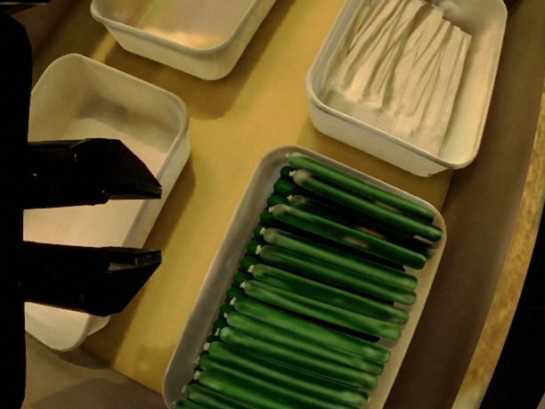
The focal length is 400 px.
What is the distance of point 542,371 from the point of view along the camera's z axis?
2.067 feet

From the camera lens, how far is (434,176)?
367 mm

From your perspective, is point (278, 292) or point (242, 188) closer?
point (278, 292)

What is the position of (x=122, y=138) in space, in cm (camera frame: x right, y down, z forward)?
(-14.7, -6.4, 37.0)

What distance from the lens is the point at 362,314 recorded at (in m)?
0.282

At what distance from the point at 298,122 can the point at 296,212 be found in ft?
0.415

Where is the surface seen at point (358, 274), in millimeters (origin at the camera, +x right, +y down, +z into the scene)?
(61, 49, 277)

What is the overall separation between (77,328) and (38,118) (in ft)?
0.632

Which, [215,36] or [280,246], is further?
[215,36]

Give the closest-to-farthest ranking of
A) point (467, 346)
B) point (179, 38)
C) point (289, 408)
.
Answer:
point (467, 346) < point (289, 408) < point (179, 38)

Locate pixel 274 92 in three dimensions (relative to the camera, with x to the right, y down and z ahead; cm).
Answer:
(0.1, -11.0, 38.3)

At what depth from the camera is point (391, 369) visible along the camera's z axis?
10.50 inches

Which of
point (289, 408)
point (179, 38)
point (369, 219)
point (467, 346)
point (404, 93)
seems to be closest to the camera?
point (467, 346)

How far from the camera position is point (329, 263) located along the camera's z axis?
28.0 cm

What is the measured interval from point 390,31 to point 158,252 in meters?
0.332

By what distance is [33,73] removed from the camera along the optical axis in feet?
1.275

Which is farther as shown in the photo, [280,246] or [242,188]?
[242,188]

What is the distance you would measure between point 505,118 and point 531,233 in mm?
122

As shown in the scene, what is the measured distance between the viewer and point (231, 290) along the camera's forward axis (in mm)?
287

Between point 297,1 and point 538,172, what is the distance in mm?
316

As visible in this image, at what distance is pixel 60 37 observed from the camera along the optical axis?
1.306 ft

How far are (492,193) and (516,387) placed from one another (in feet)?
1.998

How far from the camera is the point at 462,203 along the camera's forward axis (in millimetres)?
312
